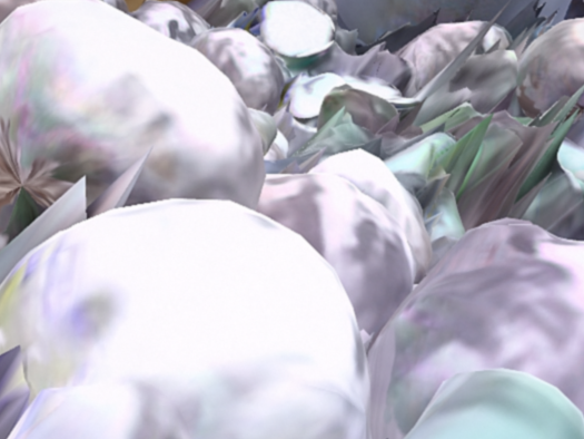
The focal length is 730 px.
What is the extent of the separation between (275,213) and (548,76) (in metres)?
0.224

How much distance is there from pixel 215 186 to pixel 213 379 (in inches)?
1.63

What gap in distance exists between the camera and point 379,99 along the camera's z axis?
10.64 inches

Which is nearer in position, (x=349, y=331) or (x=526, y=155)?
(x=349, y=331)

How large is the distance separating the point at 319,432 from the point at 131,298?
0.078ft

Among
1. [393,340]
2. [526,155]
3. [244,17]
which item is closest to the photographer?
[393,340]

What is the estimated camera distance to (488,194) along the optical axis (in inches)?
10.04

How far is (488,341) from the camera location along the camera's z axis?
0.115 meters

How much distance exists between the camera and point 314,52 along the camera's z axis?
38.5cm

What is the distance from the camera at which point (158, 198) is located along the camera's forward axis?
0.346 feet

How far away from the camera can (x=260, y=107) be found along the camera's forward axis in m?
0.351

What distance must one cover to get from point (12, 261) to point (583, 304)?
0.085m

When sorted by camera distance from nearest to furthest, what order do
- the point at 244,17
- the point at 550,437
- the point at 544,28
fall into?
the point at 550,437 → the point at 544,28 → the point at 244,17

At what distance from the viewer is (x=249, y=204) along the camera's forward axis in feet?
0.373

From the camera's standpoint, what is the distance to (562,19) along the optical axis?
0.450 meters

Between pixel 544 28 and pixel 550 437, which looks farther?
pixel 544 28

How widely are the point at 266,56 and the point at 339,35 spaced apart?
0.068m

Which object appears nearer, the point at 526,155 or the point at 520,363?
the point at 520,363

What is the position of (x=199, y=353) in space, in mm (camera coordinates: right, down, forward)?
(-9, 13, 72)

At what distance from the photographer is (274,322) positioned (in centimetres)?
7.5

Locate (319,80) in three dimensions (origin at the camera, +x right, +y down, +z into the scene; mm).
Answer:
(14, -69, 367)

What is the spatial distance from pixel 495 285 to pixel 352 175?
7.6 cm

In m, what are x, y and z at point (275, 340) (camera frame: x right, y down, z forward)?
(-0.002, 0.012, 0.074)
